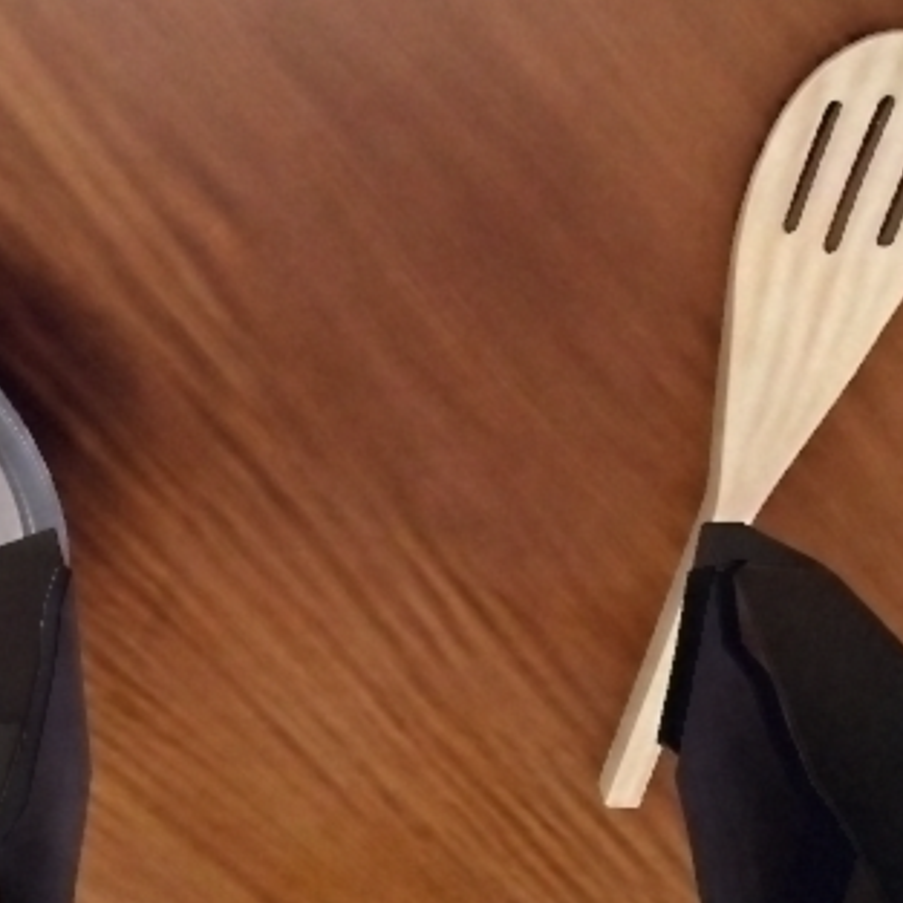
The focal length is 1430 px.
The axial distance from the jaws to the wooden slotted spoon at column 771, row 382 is 8 cm.
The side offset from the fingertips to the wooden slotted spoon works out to 6 cm to the right.
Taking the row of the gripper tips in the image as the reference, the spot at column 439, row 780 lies below it.
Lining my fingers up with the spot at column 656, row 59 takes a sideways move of 4 cm to the right.
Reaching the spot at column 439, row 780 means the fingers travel 2 cm to the right, 11 cm down and 9 cm forward.
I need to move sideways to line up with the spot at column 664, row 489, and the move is 5 cm to the right.
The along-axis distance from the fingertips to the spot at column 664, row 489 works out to 9 cm.
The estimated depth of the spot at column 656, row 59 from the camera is 20 cm.
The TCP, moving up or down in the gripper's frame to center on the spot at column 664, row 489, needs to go 5 cm down.
